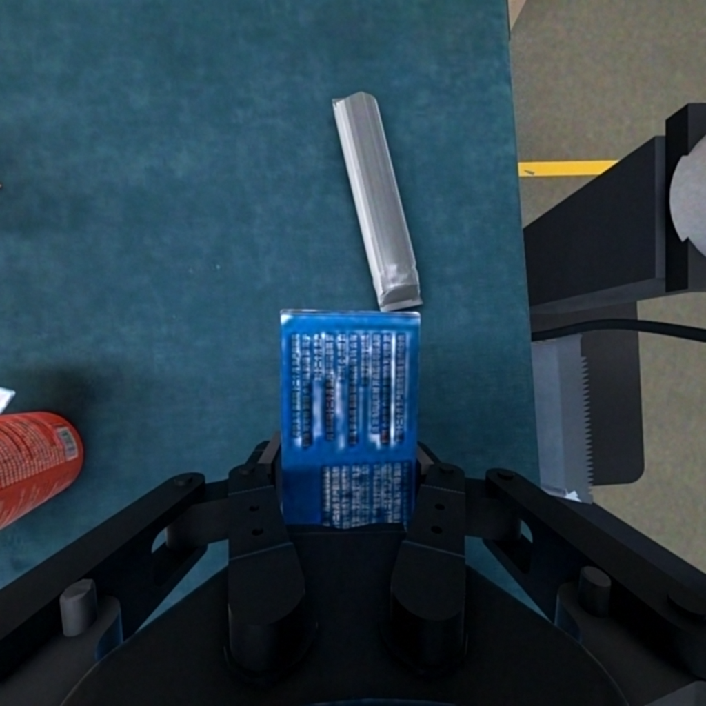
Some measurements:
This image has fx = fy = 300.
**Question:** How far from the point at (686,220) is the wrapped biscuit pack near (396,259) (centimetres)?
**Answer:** 27.2 centimetres.

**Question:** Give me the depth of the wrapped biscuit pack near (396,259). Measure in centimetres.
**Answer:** 26.1 centimetres.

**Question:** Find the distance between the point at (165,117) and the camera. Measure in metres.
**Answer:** 0.298 metres.

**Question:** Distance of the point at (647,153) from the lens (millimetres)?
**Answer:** 308 millimetres.

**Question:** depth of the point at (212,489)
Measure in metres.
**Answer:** 0.101 metres.

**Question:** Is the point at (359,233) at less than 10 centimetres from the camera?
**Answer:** Nope.

